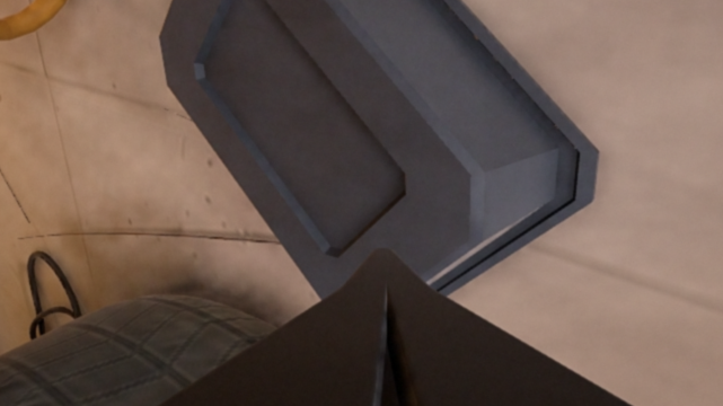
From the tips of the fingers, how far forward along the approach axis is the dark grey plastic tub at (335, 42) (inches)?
2.6 inches.

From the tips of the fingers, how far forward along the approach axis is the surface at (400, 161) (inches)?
1.9 inches.

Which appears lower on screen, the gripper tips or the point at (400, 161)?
The gripper tips.

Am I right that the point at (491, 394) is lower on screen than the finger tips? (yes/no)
Yes.

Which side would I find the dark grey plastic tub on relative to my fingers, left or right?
Left.

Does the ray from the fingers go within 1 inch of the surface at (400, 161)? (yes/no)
Yes.

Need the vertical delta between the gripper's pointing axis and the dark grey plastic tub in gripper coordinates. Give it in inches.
Up by 1.7 inches.

